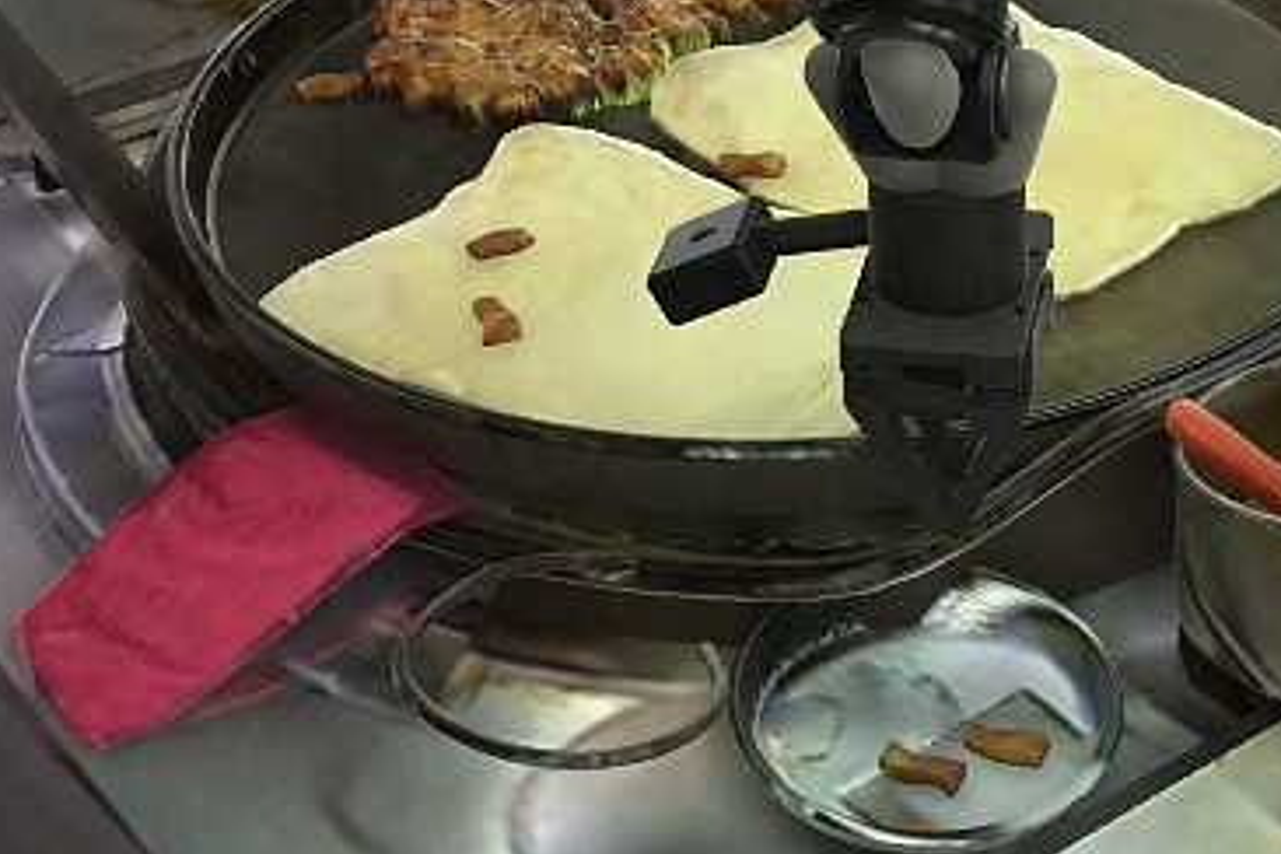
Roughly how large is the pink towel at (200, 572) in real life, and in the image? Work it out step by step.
Physical span ≈ 17.0 cm
Opposite edges: (38, 688), (384, 442)
Apparent span = √((384 - 38)² + (688 - 442)²) = 425 px
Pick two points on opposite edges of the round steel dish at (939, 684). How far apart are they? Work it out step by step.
Physical span ≈ 14.9 cm
Opposite edges: (742, 750), (1119, 683)
Apparent span = √((1119 - 742)² + (750 - 683)²) = 383 px
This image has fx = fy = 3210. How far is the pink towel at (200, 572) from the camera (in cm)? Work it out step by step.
Depth = focal length · physical span / apparent span = 3210 · 17.0 / 425 = 128.4 cm
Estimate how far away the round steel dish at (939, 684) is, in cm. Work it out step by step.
Depth = focal length · physical span / apparent span = 3210 · 14.9 / 383 = 124.9 cm
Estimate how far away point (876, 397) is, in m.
1.15
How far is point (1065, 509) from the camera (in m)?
1.29
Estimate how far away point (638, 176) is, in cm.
150.4
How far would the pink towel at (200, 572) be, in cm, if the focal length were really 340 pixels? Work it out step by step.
Depth = focal length · physical span / apparent span = 340 · 17.0 / 425 = 13.6 cm
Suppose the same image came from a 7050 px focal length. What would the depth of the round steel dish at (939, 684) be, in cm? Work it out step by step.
Depth = focal length · physical span / apparent span = 7050 · 14.9 / 383 = 274.3 cm
